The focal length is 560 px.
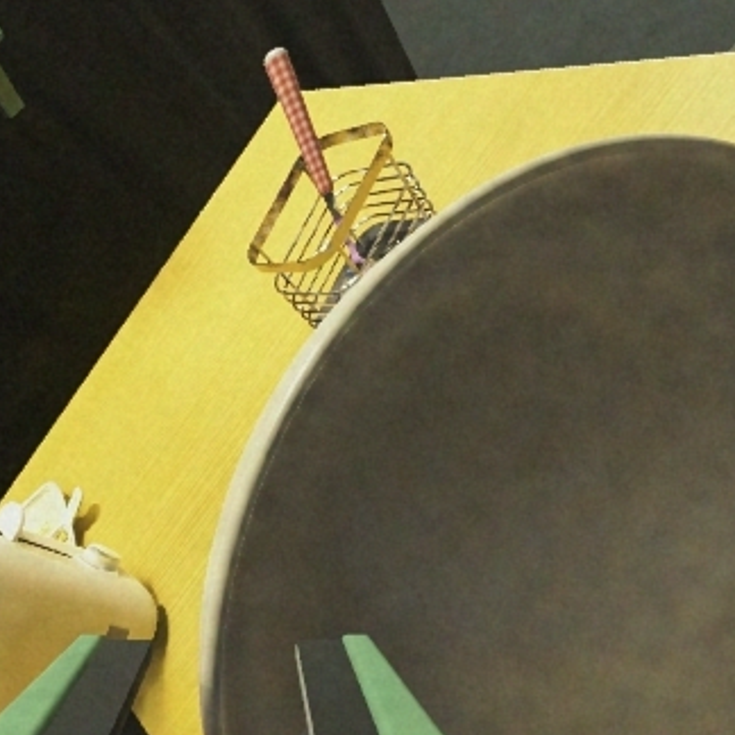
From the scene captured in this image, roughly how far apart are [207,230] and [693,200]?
59.5cm

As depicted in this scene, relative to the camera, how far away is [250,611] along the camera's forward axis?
11.4cm

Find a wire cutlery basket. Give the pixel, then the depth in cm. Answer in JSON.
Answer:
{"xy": [386, 234], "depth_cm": 47.3}

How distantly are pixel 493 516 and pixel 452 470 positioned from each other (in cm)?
1.8

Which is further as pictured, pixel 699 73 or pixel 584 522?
pixel 699 73

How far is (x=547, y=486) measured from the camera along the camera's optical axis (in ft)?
0.518

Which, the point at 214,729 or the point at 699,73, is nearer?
the point at 214,729

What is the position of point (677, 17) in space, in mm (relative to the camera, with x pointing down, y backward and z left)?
(-729, -1611, -641)

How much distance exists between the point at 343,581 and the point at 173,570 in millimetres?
336

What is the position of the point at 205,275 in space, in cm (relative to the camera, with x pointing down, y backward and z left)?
(-9.4, -62.6, 18.5)

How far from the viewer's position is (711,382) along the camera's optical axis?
186 millimetres

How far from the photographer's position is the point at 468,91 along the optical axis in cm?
53.9

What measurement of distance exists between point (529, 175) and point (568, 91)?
1.299ft

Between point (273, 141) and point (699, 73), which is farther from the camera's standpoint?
point (273, 141)

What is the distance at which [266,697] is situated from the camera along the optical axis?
115mm

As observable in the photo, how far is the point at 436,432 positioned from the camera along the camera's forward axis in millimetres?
142

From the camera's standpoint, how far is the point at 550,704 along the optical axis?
0.156 meters

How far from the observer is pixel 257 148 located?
2.335 ft
